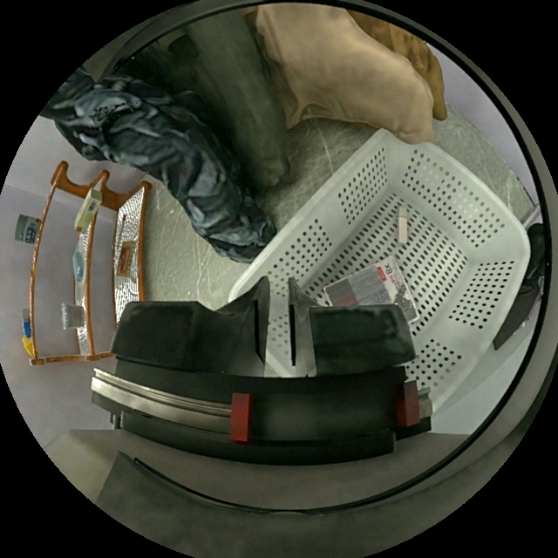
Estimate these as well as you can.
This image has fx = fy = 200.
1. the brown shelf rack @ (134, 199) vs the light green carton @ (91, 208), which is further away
The brown shelf rack.
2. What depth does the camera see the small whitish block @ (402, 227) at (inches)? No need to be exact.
About 10 in.
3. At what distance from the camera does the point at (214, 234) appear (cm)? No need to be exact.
About 23 cm.
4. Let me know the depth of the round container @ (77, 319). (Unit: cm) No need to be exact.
About 26 cm.
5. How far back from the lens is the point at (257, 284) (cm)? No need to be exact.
About 12 cm.
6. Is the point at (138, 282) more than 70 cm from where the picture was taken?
No.
